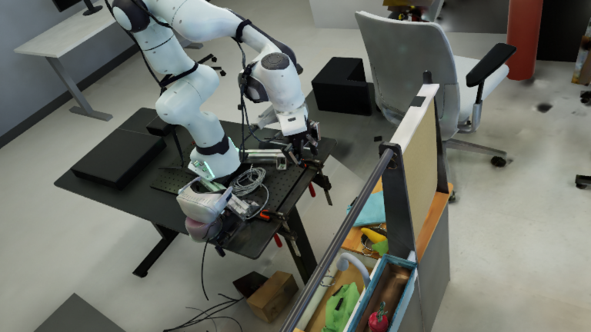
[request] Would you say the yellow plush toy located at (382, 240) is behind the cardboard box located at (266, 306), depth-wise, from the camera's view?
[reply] nope
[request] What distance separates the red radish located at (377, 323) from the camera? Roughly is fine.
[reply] 1.1 metres
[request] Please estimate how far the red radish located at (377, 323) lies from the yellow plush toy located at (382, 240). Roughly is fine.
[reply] 0.4 metres
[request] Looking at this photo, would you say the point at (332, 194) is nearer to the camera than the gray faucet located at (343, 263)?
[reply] nope
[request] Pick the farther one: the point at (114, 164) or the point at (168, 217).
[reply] the point at (114, 164)
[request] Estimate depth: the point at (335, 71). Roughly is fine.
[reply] 3.0 metres
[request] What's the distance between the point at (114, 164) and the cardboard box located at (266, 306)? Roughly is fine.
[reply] 0.9 metres
